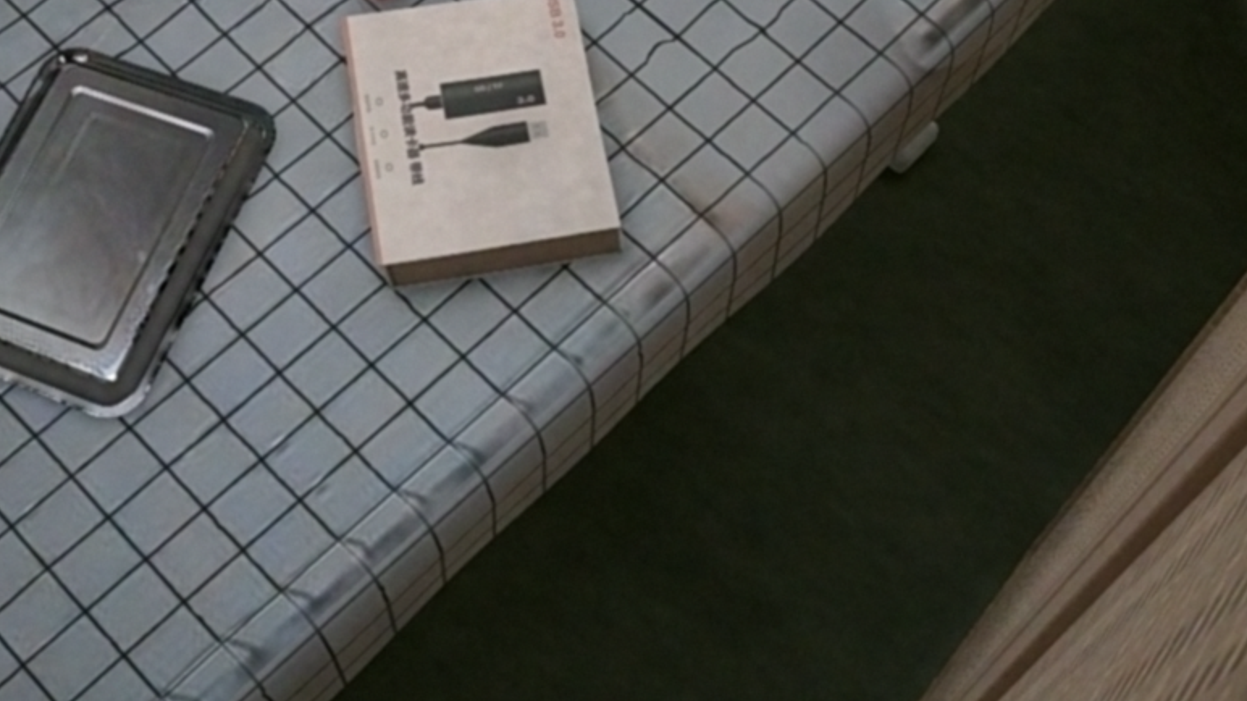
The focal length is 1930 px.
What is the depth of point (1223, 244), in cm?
215.4
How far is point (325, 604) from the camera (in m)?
1.197
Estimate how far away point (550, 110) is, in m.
1.321
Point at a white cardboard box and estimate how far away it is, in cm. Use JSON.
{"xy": [472, 100], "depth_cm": 132.4}
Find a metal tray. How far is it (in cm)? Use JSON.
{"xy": [142, 180], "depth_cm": 132.3}
